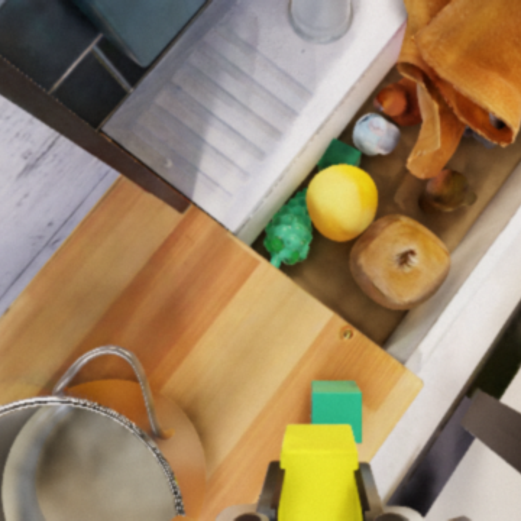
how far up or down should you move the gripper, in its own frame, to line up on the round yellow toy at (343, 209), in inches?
5.6 inches up
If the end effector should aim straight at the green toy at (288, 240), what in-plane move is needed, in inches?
0.9 inches left, 4.7 inches up
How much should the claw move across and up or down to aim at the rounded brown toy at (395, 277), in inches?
2.3 inches right, 3.5 inches up
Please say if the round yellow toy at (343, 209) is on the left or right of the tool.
right
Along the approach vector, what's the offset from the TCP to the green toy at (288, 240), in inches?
5.9 inches
